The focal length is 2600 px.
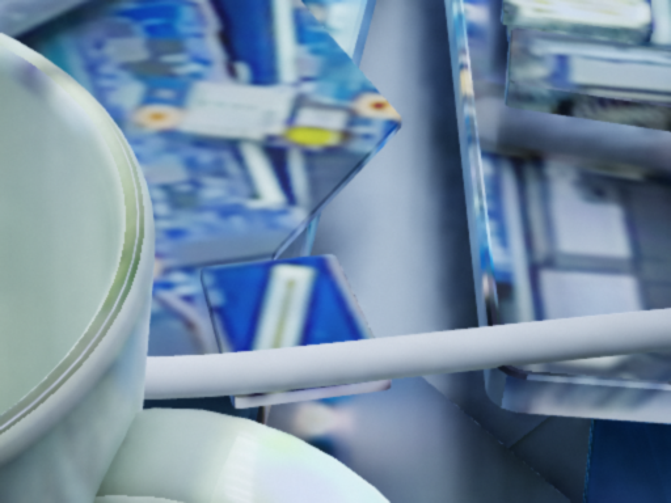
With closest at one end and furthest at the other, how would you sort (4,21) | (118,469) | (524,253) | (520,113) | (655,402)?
1. (118,469)
2. (655,402)
3. (524,253)
4. (520,113)
5. (4,21)

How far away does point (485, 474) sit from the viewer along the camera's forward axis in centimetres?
43.7

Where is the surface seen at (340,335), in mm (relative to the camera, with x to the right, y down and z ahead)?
(1, 13, 414)

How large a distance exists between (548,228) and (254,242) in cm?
4.9

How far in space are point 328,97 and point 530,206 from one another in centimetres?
5.4

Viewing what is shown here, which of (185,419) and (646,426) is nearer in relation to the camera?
(185,419)

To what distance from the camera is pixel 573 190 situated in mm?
443

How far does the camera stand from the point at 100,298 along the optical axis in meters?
0.270

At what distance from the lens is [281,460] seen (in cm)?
25.0

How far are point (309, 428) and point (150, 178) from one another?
5.2cm

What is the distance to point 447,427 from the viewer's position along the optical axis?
0.446 meters

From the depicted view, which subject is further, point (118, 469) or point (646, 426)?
point (646, 426)

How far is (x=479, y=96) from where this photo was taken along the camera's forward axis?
1.526 ft

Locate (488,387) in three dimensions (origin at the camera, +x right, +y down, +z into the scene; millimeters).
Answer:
(23, 21, 398)

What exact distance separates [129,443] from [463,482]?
0.189 metres

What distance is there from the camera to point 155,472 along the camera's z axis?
248mm

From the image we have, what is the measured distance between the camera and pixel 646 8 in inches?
18.32

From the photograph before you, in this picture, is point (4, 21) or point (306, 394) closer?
point (306, 394)

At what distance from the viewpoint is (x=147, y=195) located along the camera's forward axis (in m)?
0.258

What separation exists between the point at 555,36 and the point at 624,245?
0.041 m

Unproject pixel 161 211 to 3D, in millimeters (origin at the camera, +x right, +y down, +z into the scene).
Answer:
(-30, -7, 444)

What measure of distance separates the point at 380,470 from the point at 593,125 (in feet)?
0.244

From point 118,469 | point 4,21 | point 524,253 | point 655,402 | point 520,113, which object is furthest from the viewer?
point 4,21
